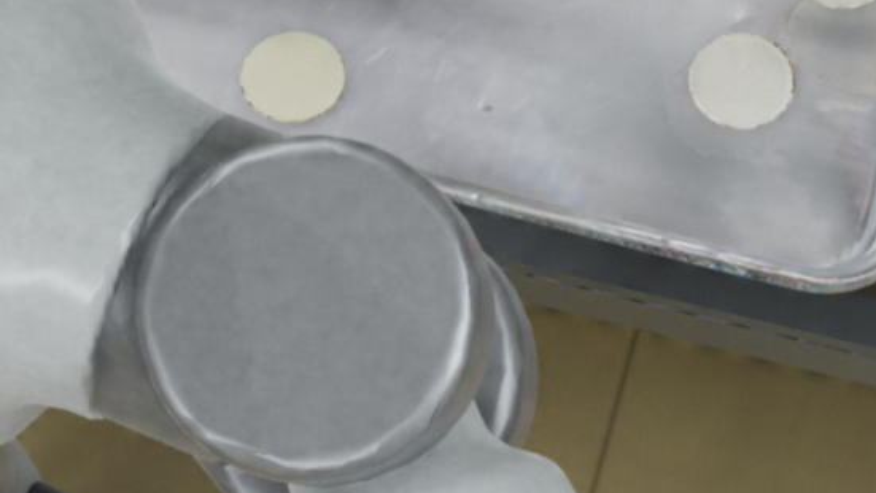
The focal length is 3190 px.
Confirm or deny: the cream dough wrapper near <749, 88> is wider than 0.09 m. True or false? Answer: False
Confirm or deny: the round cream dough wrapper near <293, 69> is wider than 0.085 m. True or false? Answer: False
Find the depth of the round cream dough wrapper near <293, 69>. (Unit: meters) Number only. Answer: 1.35
